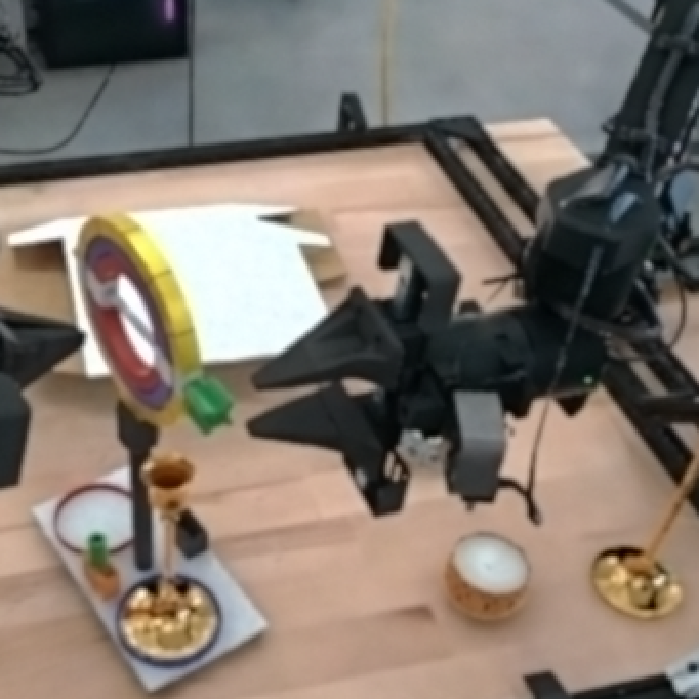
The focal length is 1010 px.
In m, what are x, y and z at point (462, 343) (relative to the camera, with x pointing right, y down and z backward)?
(0.059, -0.003, -0.563)

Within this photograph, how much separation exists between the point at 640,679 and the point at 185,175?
28.68 inches

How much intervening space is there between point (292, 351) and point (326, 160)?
718mm

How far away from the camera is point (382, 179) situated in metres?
1.204

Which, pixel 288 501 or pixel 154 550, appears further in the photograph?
pixel 288 501

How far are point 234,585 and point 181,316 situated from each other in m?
0.277

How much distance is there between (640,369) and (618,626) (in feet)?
0.985

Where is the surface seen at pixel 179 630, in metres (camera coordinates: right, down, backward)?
(-0.118, 0.194, -0.681)

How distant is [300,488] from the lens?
83.1cm

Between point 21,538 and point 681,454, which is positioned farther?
point 681,454

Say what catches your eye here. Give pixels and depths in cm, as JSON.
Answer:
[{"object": "pedestal", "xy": [74, 519], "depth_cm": 75.3}, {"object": "gold candle holder", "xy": [185, 622], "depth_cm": 68.5}]

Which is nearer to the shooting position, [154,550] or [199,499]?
[154,550]

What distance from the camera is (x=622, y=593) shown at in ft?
2.571

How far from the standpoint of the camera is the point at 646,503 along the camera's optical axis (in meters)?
0.868

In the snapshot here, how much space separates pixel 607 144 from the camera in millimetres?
647

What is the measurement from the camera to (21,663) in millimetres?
676

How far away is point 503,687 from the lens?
71.7cm

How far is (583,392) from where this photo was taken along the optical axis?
62.4 centimetres
